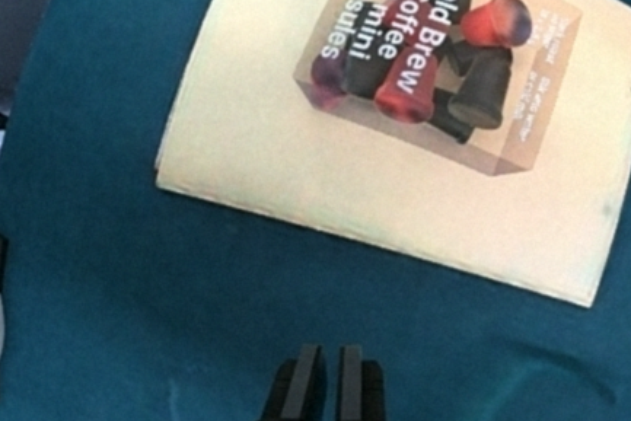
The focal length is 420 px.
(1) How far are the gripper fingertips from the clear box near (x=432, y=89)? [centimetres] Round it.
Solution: ~12 cm
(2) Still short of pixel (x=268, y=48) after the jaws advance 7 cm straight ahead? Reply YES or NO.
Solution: YES
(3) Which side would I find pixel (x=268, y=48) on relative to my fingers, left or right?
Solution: left
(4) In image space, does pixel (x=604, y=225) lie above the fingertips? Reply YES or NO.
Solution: YES
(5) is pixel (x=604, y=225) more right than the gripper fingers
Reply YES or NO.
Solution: YES
